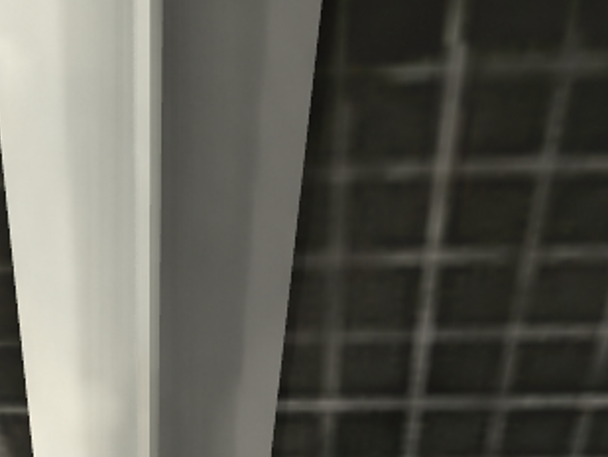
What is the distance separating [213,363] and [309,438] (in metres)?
0.018

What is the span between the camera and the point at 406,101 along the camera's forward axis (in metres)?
0.081

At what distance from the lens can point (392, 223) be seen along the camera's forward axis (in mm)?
88

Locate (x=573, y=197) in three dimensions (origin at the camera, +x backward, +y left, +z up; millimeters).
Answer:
(-88, -26, 3)

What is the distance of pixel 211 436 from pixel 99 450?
13 millimetres

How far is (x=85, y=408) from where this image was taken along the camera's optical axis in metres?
0.093

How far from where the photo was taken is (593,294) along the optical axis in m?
0.093

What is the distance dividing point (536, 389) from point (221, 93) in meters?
0.051

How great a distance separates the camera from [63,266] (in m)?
0.084

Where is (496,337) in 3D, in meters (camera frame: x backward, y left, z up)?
(-0.096, -0.021, -0.012)

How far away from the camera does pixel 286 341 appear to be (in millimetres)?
94

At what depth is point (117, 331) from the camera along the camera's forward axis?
0.088 metres

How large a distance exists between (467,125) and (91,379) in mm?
48

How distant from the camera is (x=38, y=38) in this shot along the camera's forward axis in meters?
0.072

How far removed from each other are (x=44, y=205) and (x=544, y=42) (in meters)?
0.049

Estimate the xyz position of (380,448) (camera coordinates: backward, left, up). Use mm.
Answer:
(-103, -9, -27)

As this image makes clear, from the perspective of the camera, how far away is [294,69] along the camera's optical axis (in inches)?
3.02
